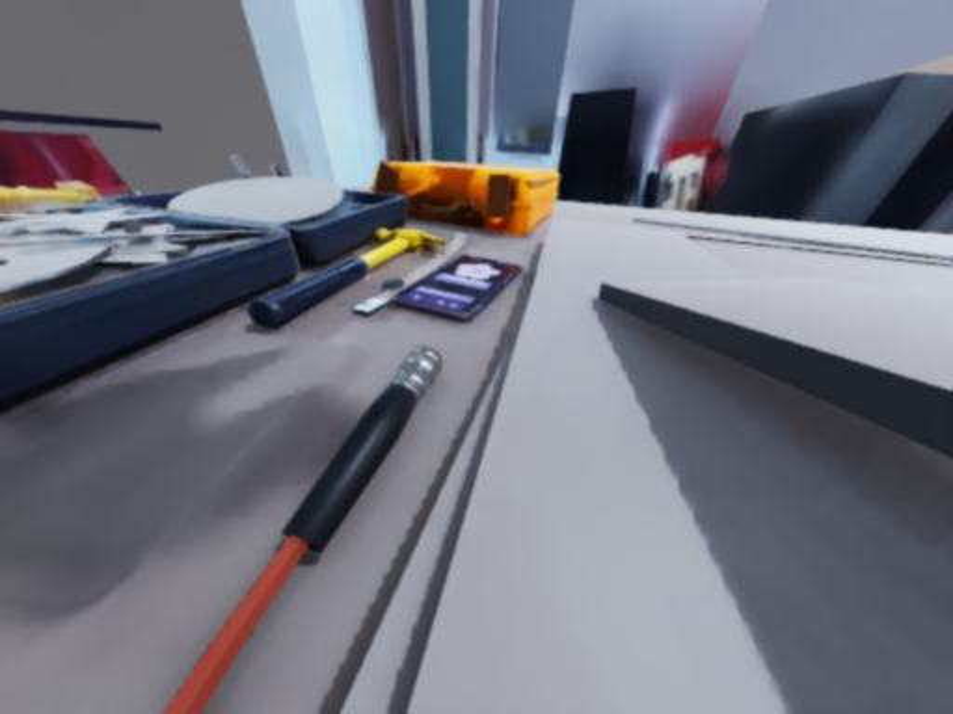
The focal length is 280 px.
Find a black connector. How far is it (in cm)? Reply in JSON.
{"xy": [347, 478], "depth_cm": 11.0}
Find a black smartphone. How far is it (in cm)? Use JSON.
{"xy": [464, 290], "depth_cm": 28.6}
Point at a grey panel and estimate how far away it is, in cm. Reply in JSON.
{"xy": [890, 370], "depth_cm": 6.3}
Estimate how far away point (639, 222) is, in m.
0.693
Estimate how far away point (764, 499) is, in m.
0.089
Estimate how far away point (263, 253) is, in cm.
25.9
